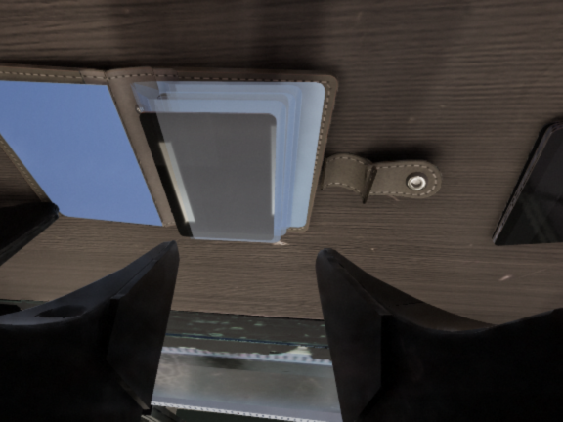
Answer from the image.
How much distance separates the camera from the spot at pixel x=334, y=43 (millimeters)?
About 128 mm.

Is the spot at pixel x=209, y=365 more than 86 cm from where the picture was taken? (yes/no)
No

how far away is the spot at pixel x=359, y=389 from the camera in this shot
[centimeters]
10.0 cm, roughly.

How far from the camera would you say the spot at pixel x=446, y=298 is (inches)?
Depth: 11.2 in.

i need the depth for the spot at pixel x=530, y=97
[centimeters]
About 14.5 cm from the camera.

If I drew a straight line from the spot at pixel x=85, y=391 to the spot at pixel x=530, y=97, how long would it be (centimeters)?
About 17.7 cm.

